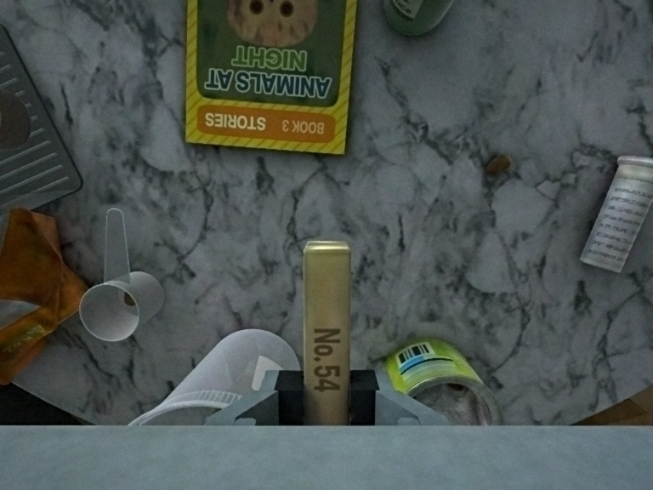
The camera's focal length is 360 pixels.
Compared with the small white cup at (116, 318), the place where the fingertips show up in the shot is lower.
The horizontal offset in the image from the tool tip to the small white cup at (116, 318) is 18 cm left.
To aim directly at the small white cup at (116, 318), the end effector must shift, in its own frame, down.
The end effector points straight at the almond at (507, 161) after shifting 15 cm right and 10 cm up.
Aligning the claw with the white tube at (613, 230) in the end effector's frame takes 22 cm right and 5 cm up.
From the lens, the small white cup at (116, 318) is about 31 cm away.
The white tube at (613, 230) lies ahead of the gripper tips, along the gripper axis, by 15 cm.
